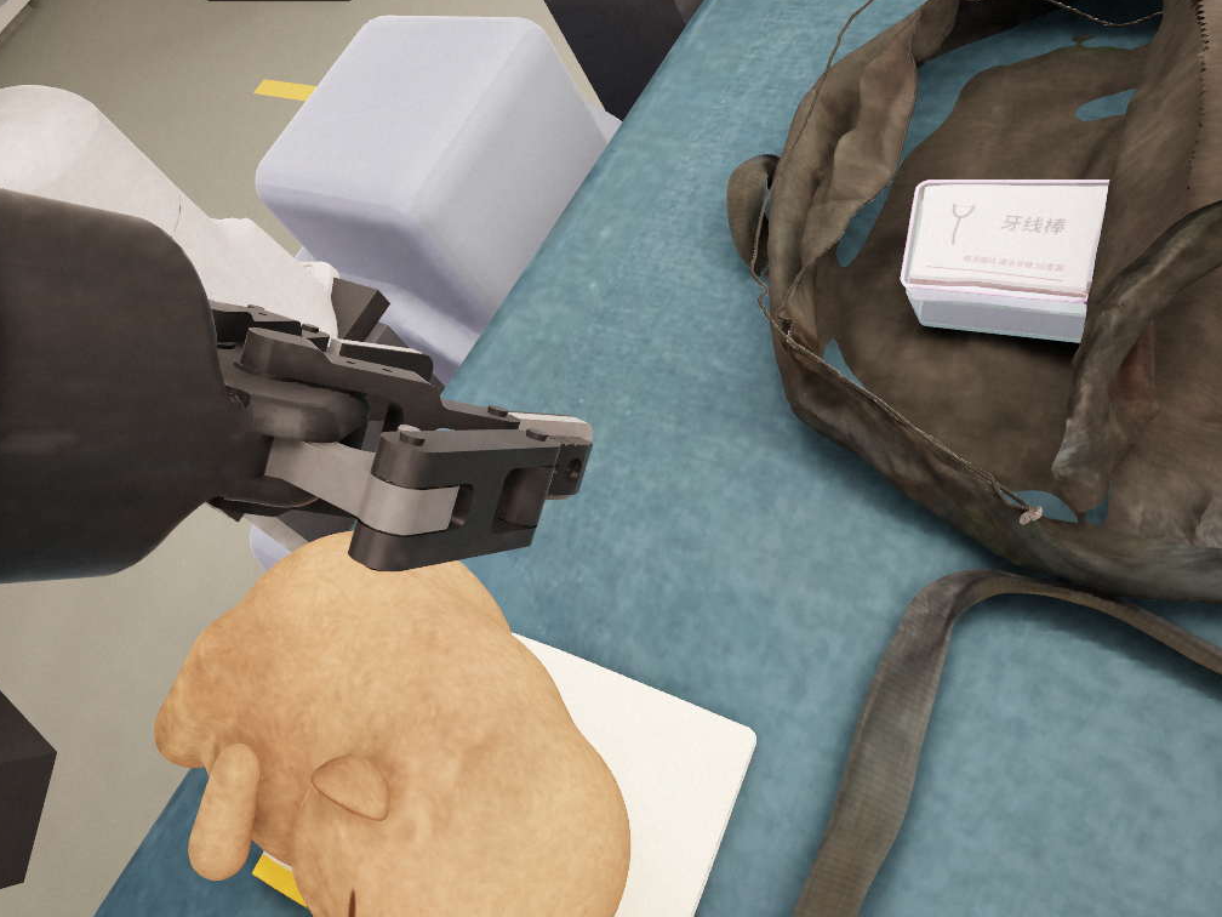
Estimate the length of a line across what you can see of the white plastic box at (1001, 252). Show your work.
Actual size ≈ 7.0 cm
Endpoints: (993, 333), (1010, 179)
Apparent size = sqrt((1010 - 993)^2 + (333 - 179)^2) = 155 px
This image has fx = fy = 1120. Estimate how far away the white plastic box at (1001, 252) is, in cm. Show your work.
Distance = focal length * actual size / apparent size = 1120 * 7.0 / 155 = 50.6 cm
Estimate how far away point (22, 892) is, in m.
1.601
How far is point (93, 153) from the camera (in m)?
0.580
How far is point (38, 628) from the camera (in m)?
1.912
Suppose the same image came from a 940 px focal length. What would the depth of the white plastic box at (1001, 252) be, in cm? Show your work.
Distance = focal length * actual size / apparent size = 940 * 7.0 / 155 = 42.5 cm
